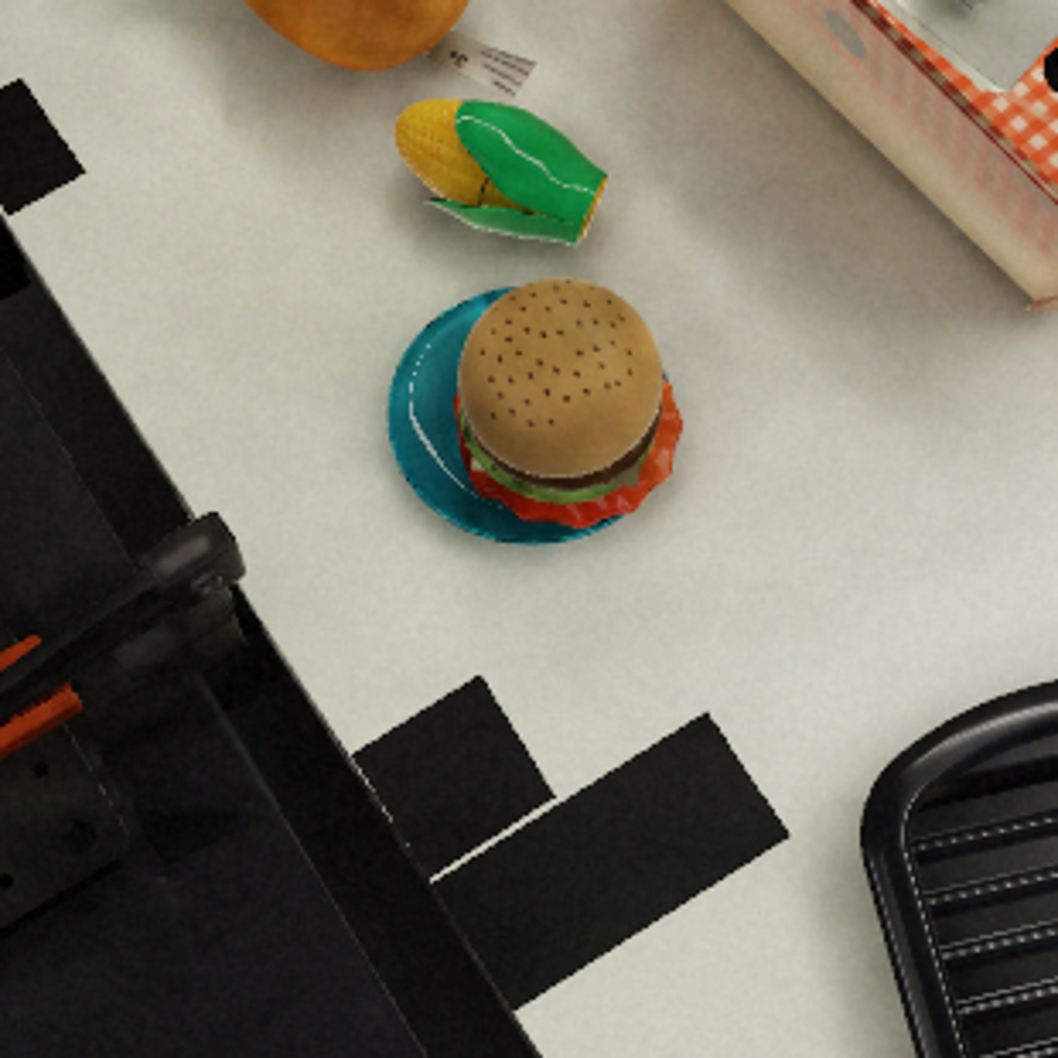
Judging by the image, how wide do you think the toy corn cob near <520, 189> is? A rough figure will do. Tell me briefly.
roughly 4 cm

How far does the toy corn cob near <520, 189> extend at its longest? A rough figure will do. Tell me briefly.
I'd say 8 cm.

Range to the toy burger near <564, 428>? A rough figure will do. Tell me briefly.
59 cm from the camera.

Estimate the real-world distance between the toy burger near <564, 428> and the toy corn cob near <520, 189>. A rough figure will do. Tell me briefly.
11 cm or so.

